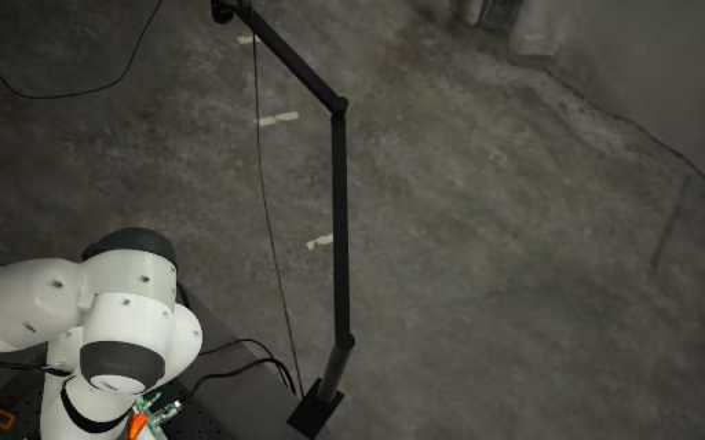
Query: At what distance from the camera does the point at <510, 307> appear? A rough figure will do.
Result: About 3.3 meters.
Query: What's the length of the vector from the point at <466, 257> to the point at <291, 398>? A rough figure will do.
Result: I'd say 1.2 meters.
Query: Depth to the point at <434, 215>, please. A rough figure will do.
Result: 3.4 meters or so.
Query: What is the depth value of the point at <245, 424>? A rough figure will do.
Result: The camera is 2.2 meters from the point at <245, 424>.
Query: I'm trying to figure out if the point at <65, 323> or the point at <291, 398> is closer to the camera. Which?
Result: That's the point at <65, 323>.
